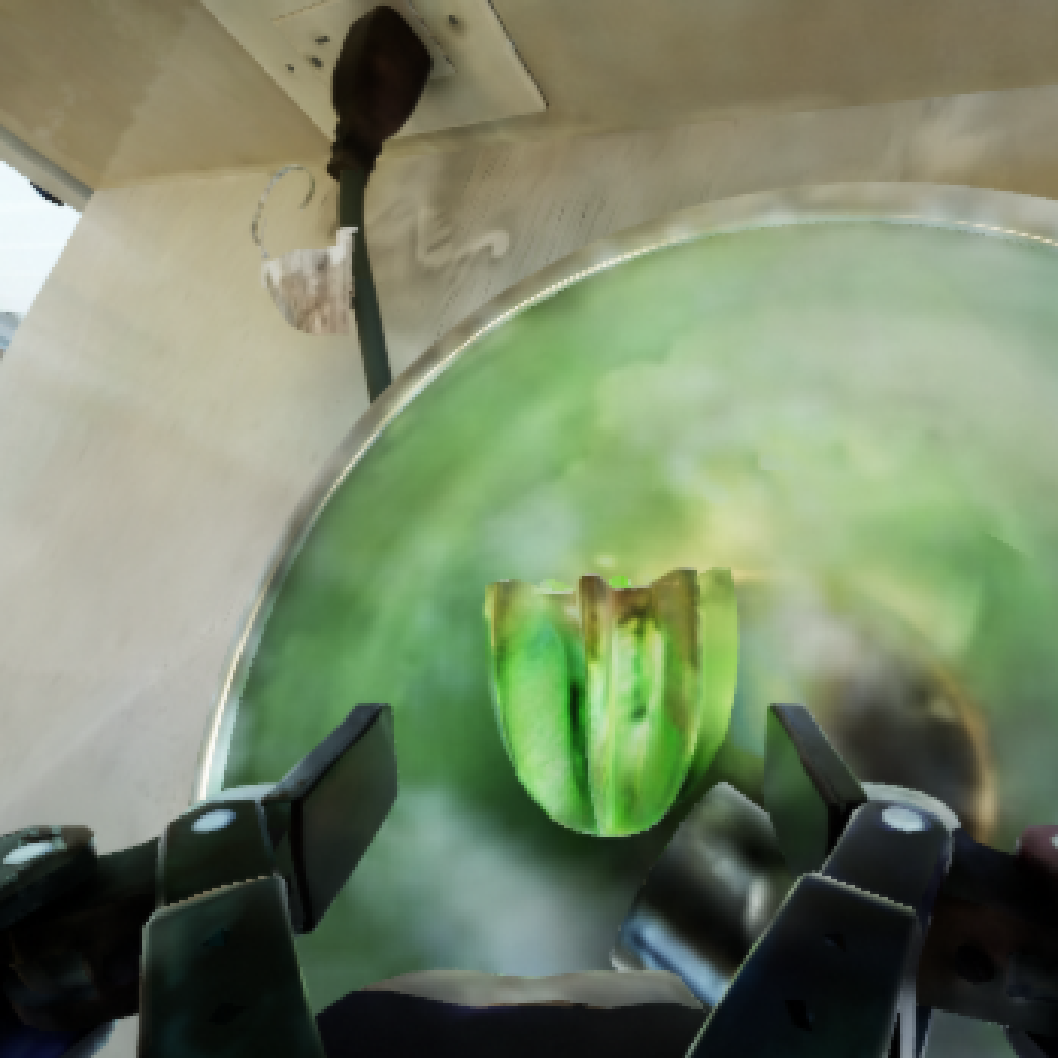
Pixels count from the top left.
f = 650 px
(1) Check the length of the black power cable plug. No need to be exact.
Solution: Roughly 6 centimeters.
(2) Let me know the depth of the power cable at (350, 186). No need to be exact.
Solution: It's 22 centimeters away.
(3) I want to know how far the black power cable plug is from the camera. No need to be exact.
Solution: Maybe 22 centimeters.
